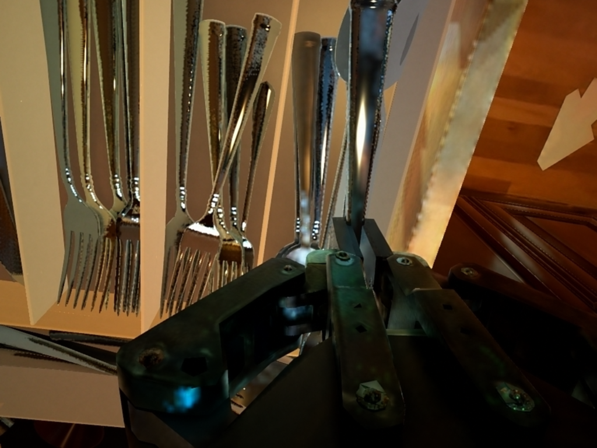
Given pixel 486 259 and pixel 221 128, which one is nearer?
pixel 221 128

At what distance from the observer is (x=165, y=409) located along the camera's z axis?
3.08 inches

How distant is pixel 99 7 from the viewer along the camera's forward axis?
0.215 m

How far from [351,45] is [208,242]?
0.170 meters

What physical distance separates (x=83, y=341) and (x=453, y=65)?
0.311m

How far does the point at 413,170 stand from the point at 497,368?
0.533 feet

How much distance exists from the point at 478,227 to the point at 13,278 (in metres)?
0.739

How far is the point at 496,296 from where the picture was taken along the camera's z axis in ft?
0.365

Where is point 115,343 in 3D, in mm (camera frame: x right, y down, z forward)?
(-140, 92, 302)

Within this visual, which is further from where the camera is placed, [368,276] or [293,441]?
[368,276]

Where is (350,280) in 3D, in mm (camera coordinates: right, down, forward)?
(15, 16, 113)

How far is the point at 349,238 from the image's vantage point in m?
0.146

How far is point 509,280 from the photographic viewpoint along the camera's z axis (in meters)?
0.117

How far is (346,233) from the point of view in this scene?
0.150 meters

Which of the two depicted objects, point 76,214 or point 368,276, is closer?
point 368,276

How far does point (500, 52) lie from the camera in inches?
6.94

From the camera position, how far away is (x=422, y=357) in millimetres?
89
